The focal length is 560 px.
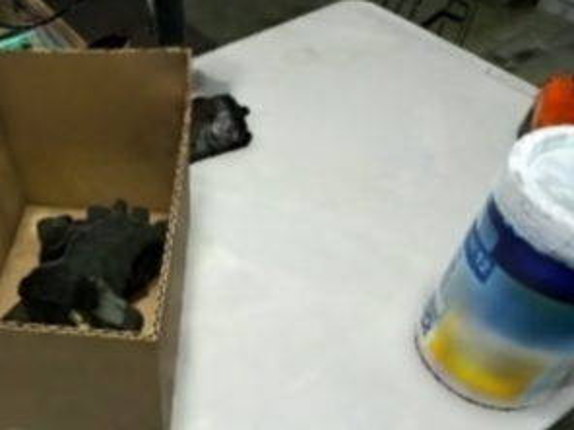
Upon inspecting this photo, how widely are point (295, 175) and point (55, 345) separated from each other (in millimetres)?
431

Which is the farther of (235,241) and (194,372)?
(235,241)

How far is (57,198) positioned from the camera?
57.5 centimetres

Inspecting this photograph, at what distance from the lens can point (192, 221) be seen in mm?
610

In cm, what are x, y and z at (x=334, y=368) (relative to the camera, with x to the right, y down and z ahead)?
(3.3, 13.3, 52.2)

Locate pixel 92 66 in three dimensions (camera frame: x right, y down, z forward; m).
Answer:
(-0.172, -0.131, 0.458)

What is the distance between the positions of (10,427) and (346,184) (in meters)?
0.441

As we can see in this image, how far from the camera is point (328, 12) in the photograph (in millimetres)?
940

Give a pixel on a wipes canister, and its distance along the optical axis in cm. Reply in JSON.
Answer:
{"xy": [483, 312], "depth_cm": 45.4}

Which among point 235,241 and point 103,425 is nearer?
point 103,425

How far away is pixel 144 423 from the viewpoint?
0.358 meters

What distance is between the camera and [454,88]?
2.710 ft

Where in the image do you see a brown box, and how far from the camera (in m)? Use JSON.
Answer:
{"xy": [8, 121], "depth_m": 0.491}

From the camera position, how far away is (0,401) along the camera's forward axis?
34.2cm

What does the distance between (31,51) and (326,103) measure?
0.429 meters

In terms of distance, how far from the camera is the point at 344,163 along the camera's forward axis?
70.1cm

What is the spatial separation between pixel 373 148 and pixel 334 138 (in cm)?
4.7

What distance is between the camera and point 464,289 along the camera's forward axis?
46.4cm

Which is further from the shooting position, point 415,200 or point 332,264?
point 415,200
